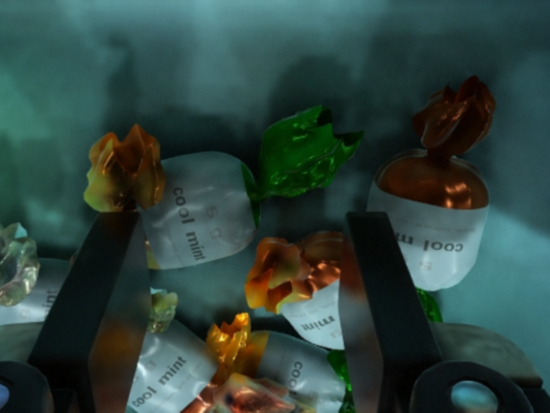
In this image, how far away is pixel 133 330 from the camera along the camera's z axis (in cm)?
9.2

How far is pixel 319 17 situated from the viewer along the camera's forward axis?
0.101m

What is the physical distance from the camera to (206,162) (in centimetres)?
10.6

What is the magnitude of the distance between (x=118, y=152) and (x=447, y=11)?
62 mm

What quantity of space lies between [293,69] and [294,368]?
0.064 meters

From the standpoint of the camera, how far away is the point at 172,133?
11.1 centimetres

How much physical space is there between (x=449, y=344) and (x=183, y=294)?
7.2cm

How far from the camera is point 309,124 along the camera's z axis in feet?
0.331

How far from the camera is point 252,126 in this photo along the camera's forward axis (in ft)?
0.365

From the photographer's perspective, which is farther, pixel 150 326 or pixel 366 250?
pixel 150 326

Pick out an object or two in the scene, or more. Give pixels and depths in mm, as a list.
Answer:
- mint (204, 208): 106 mm

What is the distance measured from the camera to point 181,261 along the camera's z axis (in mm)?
113

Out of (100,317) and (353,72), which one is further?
(353,72)

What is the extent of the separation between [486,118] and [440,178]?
0.013 m

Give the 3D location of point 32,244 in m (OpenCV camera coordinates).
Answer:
(-0.044, 0.007, 0.105)

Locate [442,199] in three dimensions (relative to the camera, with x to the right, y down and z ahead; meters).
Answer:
(0.030, -0.001, 0.105)

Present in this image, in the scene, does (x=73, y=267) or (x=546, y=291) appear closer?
(x=73, y=267)

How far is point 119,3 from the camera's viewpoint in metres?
0.099
